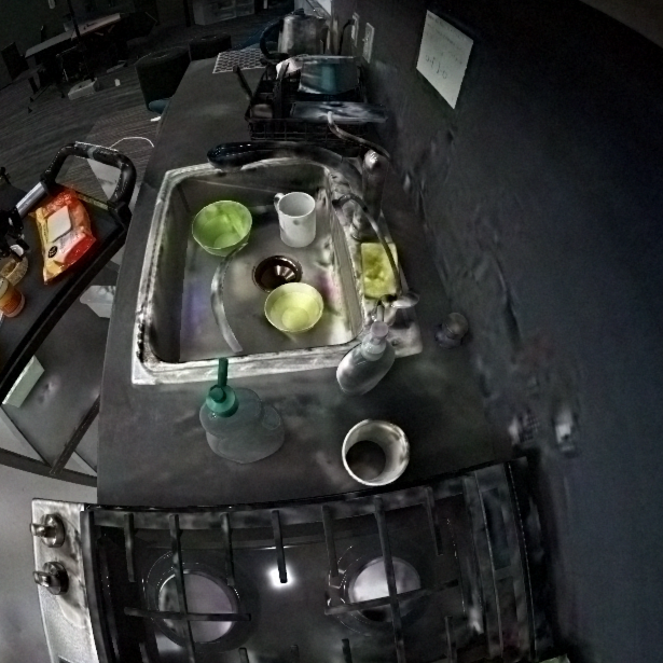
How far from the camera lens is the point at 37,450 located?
2.439 feet

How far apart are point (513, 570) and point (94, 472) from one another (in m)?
1.29

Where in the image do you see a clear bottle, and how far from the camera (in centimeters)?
(240, 430), 32.6 centimeters

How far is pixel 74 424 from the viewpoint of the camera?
0.80 m

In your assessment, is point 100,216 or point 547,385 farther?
point 100,216

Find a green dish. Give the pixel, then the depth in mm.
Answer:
(225, 220), 792 mm

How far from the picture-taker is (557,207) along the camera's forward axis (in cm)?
31.1

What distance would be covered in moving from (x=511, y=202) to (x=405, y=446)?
0.33 m

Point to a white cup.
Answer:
[303, 230]

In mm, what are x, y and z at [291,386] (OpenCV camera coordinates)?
(-59, 82, 526)

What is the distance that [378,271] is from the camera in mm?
602

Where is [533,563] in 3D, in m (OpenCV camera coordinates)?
(0.242, 0.272, 0.313)

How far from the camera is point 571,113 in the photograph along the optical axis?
9.85 inches

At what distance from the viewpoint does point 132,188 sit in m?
0.67

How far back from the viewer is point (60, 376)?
858 mm

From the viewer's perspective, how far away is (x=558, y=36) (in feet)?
0.72

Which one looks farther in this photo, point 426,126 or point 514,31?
point 426,126

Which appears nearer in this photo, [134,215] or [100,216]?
[134,215]

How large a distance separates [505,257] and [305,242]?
0.48 m

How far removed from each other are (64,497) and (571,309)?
1738 mm
